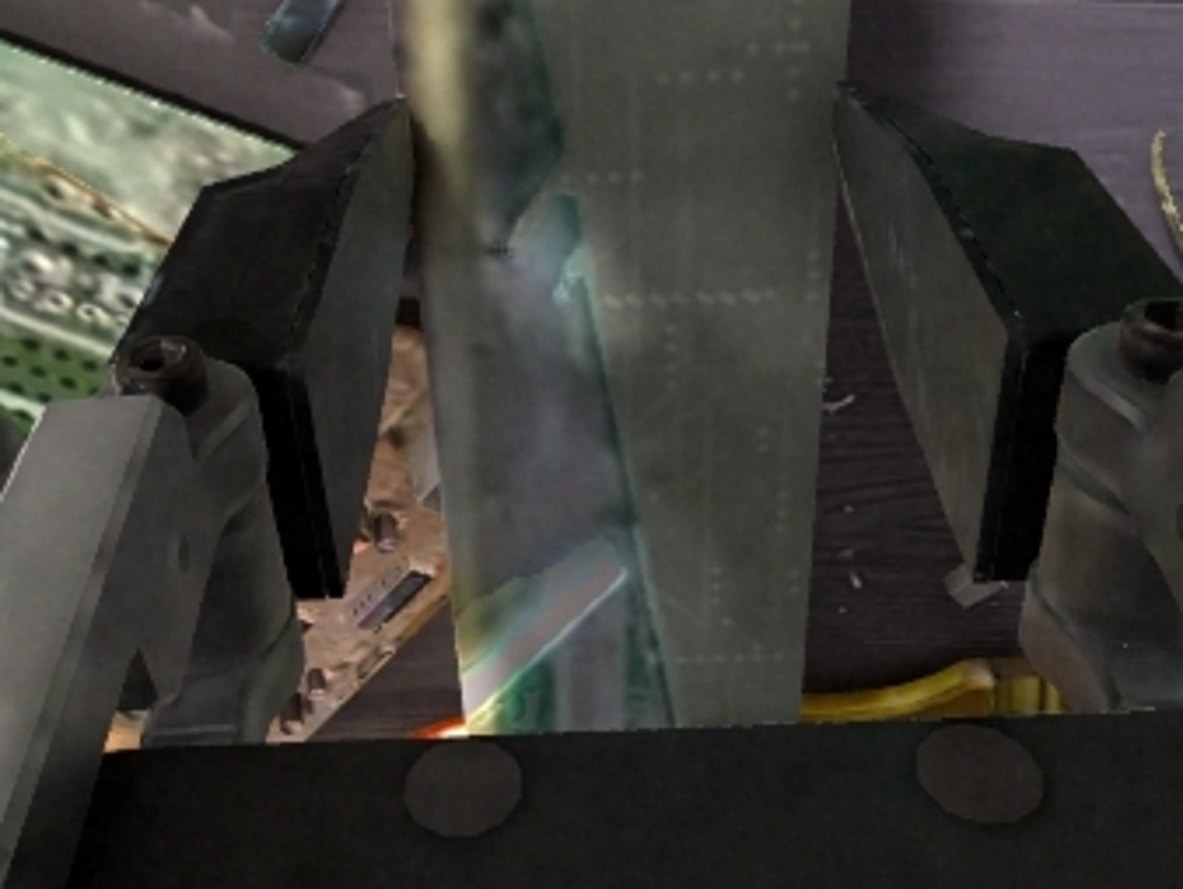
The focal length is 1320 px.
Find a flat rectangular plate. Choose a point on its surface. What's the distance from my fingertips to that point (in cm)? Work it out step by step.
Where the fingertips would meet: pixel (620, 115), depth ≈ 13.8 cm
Flat rectangular plate: pixel (544, 29), depth ≈ 13.1 cm
Forward = object depth - fingertip depth = 13.1 - 13.8 = -0.7 cm
Right of the fingertips ≈ -0.8 cm
Down from the fingertips ≈ -0.8 cm
Distance = √(forward² + right² + down²) = √((-0.7)² + (-0.8)² + (-0.8)²) = 1.3 cm
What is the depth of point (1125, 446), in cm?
7.2
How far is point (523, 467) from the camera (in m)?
0.159
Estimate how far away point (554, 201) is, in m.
0.141
